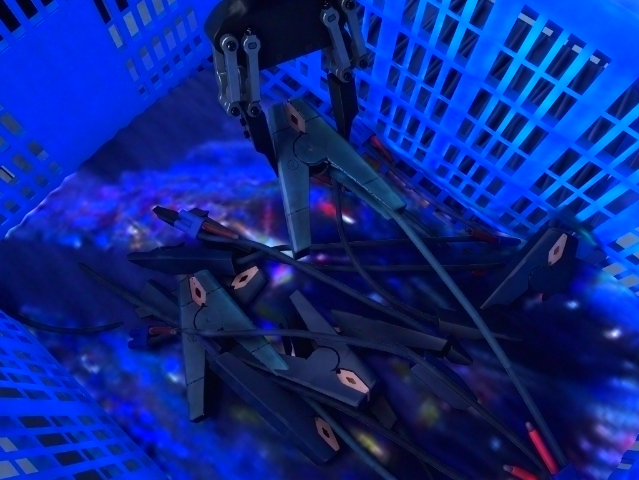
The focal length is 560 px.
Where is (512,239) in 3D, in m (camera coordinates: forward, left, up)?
(0.539, -0.185, 0.000)

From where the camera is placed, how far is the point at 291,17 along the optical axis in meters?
0.336

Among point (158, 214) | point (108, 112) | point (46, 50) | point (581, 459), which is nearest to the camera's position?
point (581, 459)

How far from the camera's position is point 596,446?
435mm

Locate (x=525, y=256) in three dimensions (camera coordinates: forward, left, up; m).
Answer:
(0.491, -0.181, -0.014)

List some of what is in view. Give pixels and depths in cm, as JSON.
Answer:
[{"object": "cable clamp", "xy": [307, 130], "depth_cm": 41.2}, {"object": "blue plastic crate", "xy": [619, 19], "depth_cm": 31.6}]

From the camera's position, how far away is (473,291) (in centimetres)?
50.9

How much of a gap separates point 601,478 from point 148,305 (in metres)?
0.393

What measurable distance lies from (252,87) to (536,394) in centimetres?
32.7

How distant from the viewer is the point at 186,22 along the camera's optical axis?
59.3 centimetres

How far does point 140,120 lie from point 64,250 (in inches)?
6.11

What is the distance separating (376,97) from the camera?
1.834 ft

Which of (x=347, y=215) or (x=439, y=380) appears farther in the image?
(x=347, y=215)

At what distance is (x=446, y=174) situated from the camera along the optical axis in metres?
0.606

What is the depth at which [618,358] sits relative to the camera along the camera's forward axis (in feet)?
1.522

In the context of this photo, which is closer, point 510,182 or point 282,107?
point 282,107

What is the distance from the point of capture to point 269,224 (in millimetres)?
544

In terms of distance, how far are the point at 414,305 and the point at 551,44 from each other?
435 millimetres
